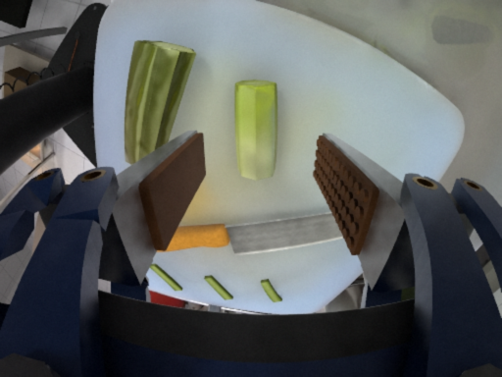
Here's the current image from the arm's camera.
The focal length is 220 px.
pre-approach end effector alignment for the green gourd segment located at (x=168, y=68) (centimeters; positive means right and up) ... [-5.2, 4.3]
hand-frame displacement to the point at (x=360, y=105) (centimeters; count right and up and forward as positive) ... [7.4, 2.1, 6.3]
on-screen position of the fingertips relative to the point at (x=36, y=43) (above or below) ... below
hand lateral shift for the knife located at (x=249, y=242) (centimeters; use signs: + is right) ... -0.8
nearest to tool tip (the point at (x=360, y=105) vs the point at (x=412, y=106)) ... point at (x=360, y=105)
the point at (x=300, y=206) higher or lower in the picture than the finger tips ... lower
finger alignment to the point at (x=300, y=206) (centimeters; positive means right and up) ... [3.9, -7.5]
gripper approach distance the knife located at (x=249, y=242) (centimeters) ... 7.5
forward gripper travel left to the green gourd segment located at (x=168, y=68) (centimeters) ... 3.0
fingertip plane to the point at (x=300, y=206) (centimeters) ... 7.9
